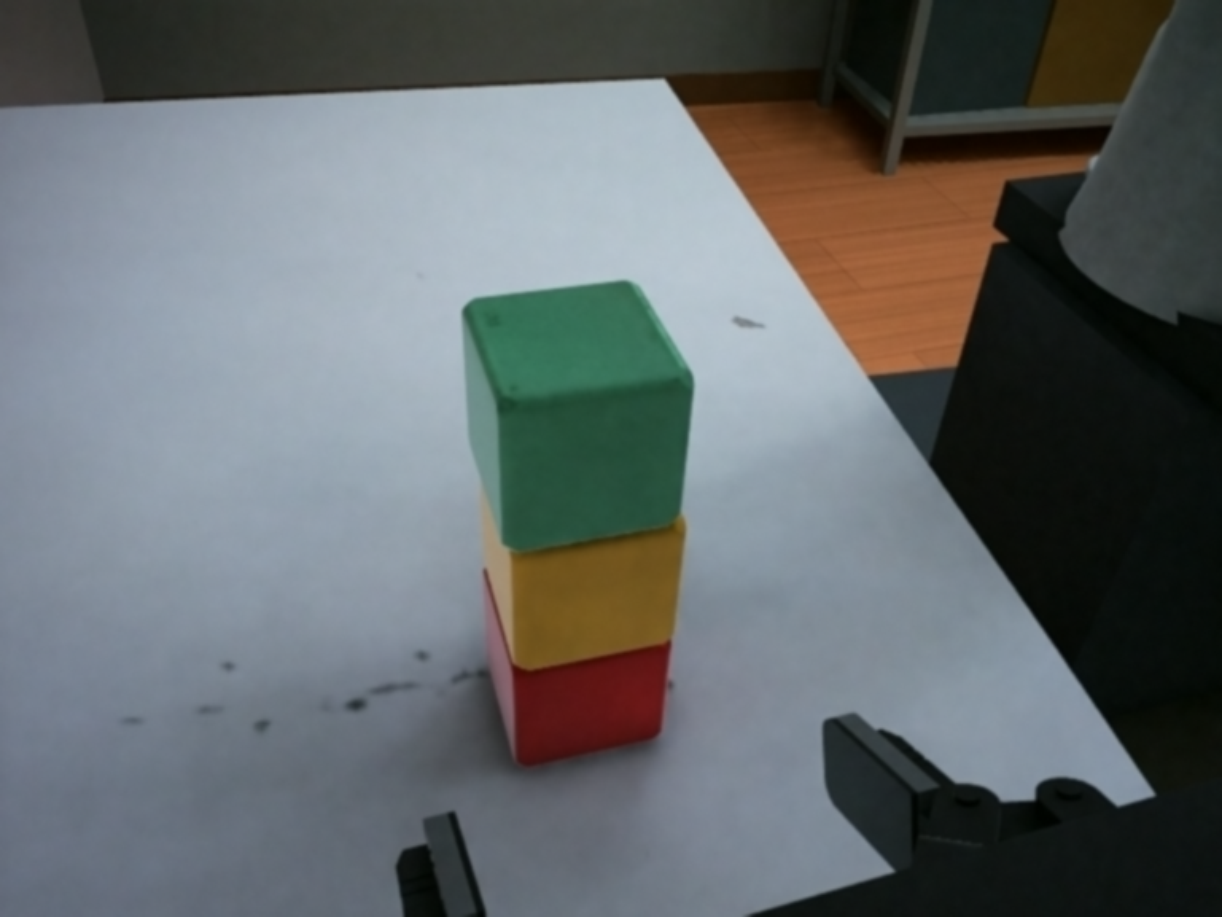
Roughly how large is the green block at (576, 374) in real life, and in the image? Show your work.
Real span ≈ 6.5 cm
Edge pixels: (566, 286), (596, 537)
Span in the image = √((596 - 566)² + (537 - 286)²) = 253 px
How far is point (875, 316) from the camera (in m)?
2.025
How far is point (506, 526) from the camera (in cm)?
27.0
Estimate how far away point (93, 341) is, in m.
0.512
